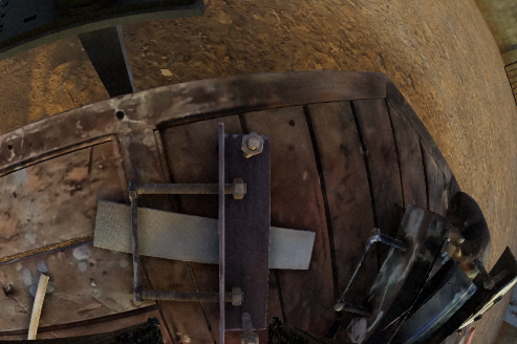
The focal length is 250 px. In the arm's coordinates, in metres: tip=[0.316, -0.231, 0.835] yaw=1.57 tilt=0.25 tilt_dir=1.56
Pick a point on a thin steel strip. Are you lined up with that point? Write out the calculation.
Thin steel strip: at (202, 242)
Spot straight below the gripper: (167, 202)
Error right in the image ~ 0.012 m
Error up in the image ~ 0.018 m (as if seen from straight overhead; perspective puts the point's pixel below the landing spot)
Image right, in the arm's axes = (cos(yaw), sin(yaw)) = (cos(1.57), sin(1.57)) = (0.001, 1.000)
Image up, in the arm's axes = (-sin(yaw), cos(yaw)) = (-1.000, 0.001)
Move = error right * image right + error up * image up = 0.012 * (0.001, 1.000) + 0.018 * (-1.000, 0.001) = (-0.018, 0.012) m
Target = tip + move = (0.316, -0.231) + (-0.018, 0.012) = (0.298, -0.219) m
Distance to move = sqrt((-0.018)**2 + 0.012**2) = 0.022 m
Lined up (within 0.02 m)? 0.022 >= 0.02, so no
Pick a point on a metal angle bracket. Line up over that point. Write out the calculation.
Metal angle bracket: at (237, 301)
Spot straight below the gripper: (167, 202)
Error right in the image ~ 0.031 m
Error up in the image ~ -0.022 m
Image right, in the arm's axes = (cos(yaw), sin(yaw)) = (cos(1.57), sin(1.57)) = (0.001, 1.000)
Image up, in the arm's axes = (-sin(yaw), cos(yaw)) = (-1.000, 0.001)
Move = error right * image right + error up * image up = 0.031 * (0.001, 1.000) + (-0.022) * (-1.000, 0.001) = (0.022, 0.031) m
Target = tip + move = (0.316, -0.231) + (0.022, 0.031) = (0.338, -0.200) m
Distance to move = sqrt(0.022**2 + 0.031**2) = 0.038 m
Lined up already (within 0.02 m)? 0.038 >= 0.02, so no
